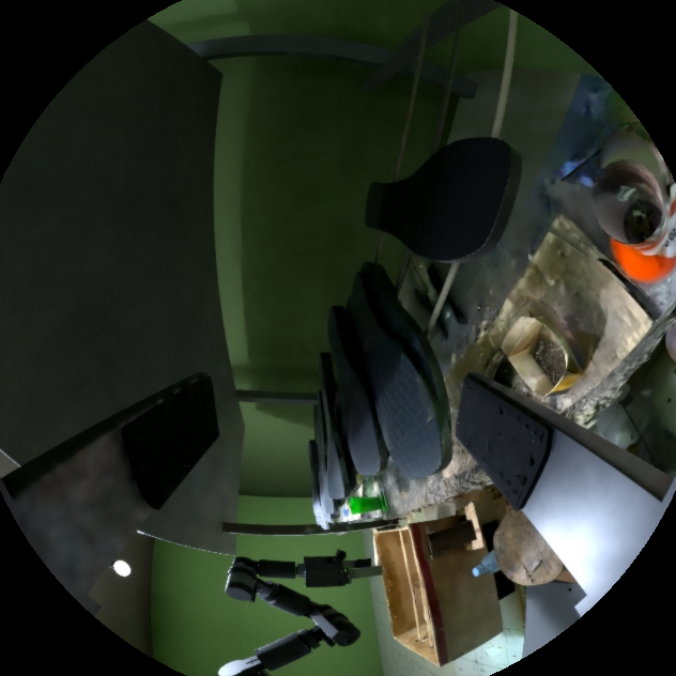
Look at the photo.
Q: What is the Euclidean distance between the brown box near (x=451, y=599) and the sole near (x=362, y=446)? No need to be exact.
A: The straight-line distance between the brown box near (x=451, y=599) and the sole near (x=362, y=446) is 31 in.
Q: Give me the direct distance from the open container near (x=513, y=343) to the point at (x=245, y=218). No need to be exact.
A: The real-world distance between the open container near (x=513, y=343) and the point at (x=245, y=218) is approximately 33 in.
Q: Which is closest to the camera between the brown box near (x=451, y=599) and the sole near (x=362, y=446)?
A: Of the brown box near (x=451, y=599) and the sole near (x=362, y=446), the one in front from the camera's view is the sole.
